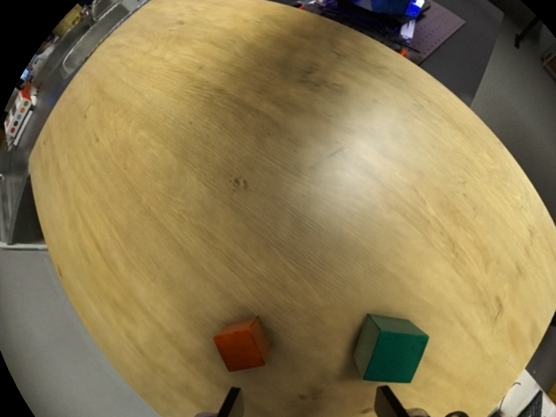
to reach the spot at pixel x=383, y=110 the gripper should move how much each direction in its frame
(in centimeters) Roughly is fine.
9 cm right, 26 cm up, 8 cm forward
to reach the spot at pixel x=415, y=159 the gripper should move how much each direction in its frame
(in centimeters) Roughly is fine.
12 cm right, 20 cm up, 8 cm forward
What is the distance that the fingertips are from the spot at pixel x=112, y=321? (in centimeters) Roughly is fine.
About 30 cm
